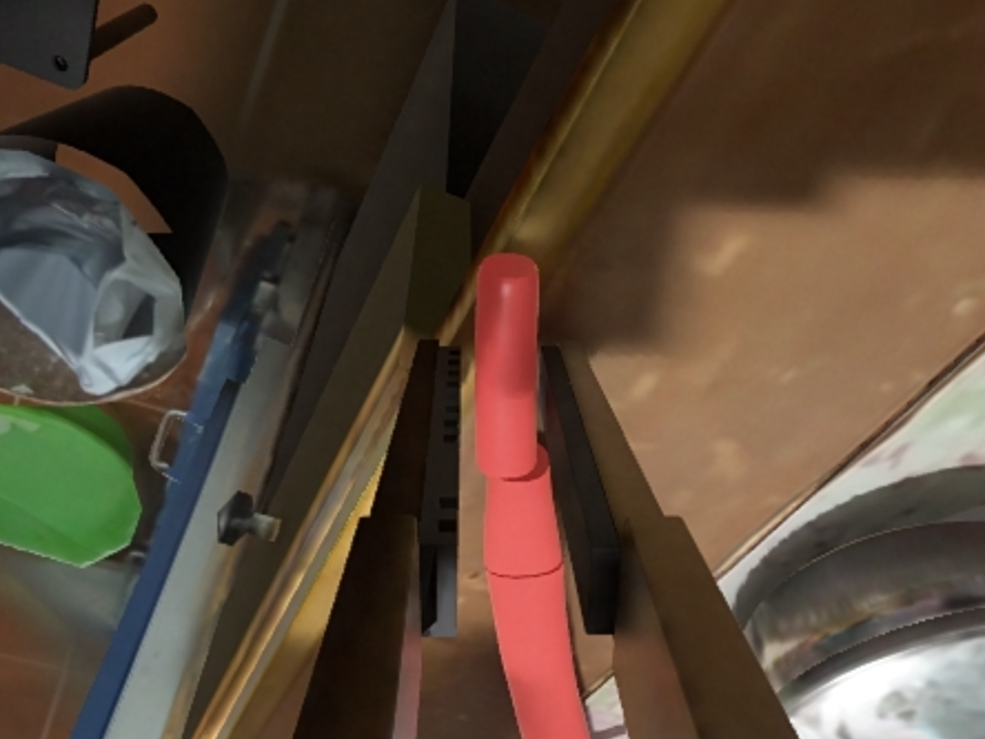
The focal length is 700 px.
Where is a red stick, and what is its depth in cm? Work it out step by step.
Position in the image: (533, 682)
Edge pixels: (508, 682), (574, 671)
Apparent size = sqrt((574 - 508)^2 + (682 - 671)^2) = 67 px
Real size ≈ 1.6 cm
Distance = focal length * real size / apparent size = 700 * 1.6 / 67 = 16.7 cm
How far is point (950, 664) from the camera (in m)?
0.12
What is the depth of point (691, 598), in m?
0.06
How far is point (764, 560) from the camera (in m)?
0.15
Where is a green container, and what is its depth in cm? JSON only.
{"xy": [32, 484], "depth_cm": 110.1}
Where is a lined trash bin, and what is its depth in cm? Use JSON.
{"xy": [34, 307], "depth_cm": 79.5}
